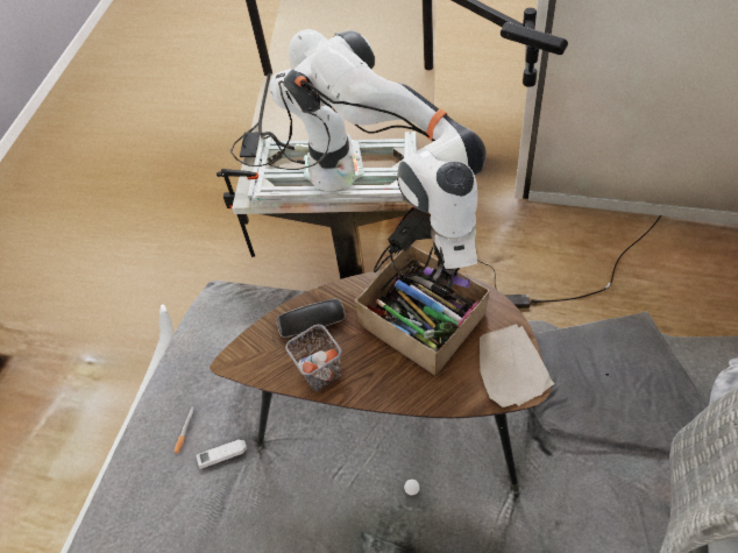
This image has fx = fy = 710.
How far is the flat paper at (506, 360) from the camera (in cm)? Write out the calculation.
True size: about 18.3 cm
Edges: (492, 331), (527, 401)
Apparent size = sqrt((527 - 492)^2 + (401 - 331)^2) = 78 px
Depth = focal length * true size / apparent size = 710 * 18.3 / 78 = 166.6 cm
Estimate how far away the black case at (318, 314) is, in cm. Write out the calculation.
True size: about 15.8 cm
Edges: (278, 327), (343, 307)
Apparent size = sqrt((343 - 278)^2 + (327 - 307)^2) = 68 px
Depth = focal length * true size / apparent size = 710 * 15.8 / 68 = 165.0 cm
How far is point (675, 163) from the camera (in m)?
2.822
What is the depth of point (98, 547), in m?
1.868
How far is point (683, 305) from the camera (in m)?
2.751
